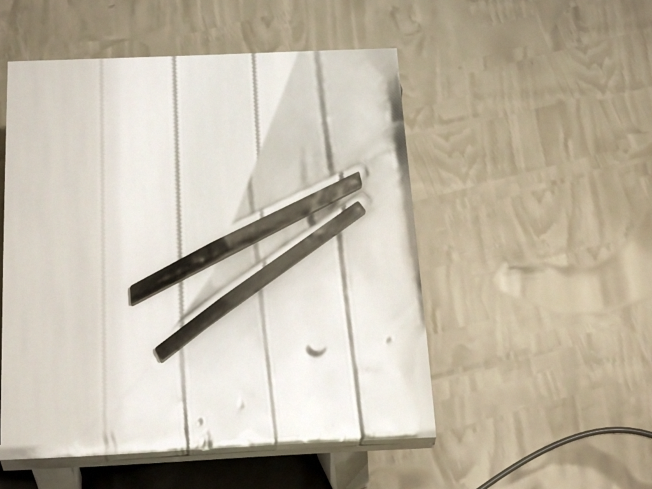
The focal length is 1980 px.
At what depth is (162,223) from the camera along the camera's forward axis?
224.2cm

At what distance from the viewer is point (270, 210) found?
225.4 cm

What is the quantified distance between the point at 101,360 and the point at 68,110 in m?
0.324

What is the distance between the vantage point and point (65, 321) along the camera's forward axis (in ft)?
7.158

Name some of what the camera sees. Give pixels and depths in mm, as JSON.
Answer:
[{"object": "long dark bar", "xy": [253, 287], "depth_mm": 2200}]

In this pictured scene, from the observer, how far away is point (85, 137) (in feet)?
7.522

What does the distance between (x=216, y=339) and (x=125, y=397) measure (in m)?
0.120

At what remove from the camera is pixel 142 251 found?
2.224 metres

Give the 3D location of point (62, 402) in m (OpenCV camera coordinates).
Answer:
(-0.284, 0.170, 2.136)

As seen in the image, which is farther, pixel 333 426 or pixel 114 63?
pixel 114 63

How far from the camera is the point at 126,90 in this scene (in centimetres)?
232.5

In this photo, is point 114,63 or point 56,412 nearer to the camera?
point 56,412

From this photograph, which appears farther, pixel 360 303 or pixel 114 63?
pixel 114 63

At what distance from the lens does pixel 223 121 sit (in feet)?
7.572

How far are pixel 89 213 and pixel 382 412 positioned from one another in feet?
1.338

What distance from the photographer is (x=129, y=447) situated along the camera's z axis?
6.931 ft

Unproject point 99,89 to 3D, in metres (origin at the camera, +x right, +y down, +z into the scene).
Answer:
(-0.265, -0.182, 2.324)

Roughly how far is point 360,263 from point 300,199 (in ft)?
0.343
